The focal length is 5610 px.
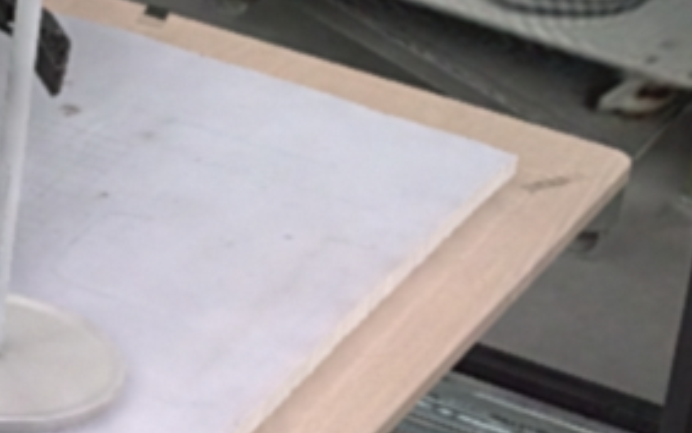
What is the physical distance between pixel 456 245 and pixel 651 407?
43.03 inches

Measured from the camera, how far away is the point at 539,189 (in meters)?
4.73

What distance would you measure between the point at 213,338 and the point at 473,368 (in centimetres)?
137.7

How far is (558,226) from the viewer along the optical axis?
4.67 m

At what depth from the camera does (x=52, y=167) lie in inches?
180.53

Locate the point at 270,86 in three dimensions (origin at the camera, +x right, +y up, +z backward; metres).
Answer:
(-0.065, 0.111, -4.788)

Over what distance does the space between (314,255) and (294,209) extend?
3.22 inches

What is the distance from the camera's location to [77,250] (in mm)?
4456

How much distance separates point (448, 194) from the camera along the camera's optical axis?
4649 mm

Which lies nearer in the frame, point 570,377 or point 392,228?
point 392,228

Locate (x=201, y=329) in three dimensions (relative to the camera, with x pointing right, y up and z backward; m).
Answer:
(-0.112, -0.087, -4.366)

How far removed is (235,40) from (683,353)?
190.9 cm

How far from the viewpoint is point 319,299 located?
14.572ft

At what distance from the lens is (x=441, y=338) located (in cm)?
445.6

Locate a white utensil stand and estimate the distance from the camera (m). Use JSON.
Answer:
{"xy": [45, 387], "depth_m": 4.218}

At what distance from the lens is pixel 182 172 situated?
461.2cm
